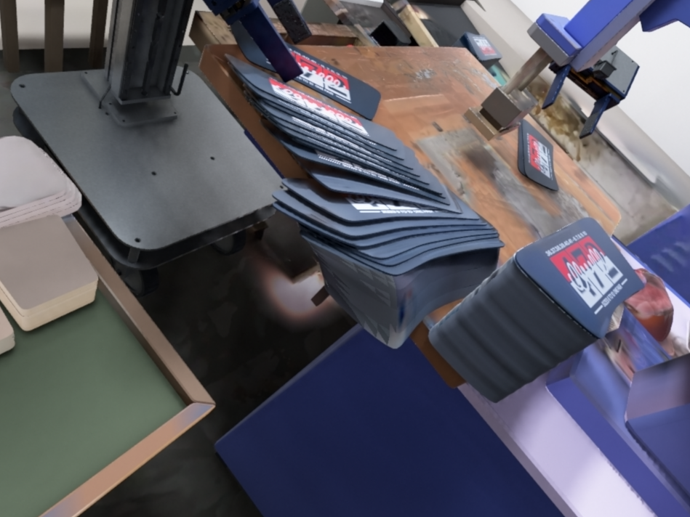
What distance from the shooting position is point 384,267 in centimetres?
34.4

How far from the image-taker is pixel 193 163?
1117 mm

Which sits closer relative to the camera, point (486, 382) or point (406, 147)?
point (486, 382)

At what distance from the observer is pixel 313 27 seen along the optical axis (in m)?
0.79

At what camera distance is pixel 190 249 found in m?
1.07

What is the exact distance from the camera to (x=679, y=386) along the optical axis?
0.47 metres

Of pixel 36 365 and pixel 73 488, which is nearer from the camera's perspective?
pixel 73 488

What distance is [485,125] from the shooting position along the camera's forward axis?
58.8 cm

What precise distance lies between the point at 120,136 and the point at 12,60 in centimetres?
73.8

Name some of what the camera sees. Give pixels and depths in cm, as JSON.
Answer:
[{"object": "grey square block", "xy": [25, 261], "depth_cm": 50.9}, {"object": "black tray", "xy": [428, 11], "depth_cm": 152.4}]

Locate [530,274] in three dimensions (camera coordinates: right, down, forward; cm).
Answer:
(14.1, 1.2, 32.3)

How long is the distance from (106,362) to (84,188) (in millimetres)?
540

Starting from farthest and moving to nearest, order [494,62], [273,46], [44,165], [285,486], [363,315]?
[494,62] → [285,486] → [44,165] → [273,46] → [363,315]

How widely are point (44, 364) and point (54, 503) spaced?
6.19 inches

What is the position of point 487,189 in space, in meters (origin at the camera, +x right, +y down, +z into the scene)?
(0.208, -0.100, 0.619)

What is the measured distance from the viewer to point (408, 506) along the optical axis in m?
0.64

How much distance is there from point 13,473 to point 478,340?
0.50 metres

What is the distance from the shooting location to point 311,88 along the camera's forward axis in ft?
1.72
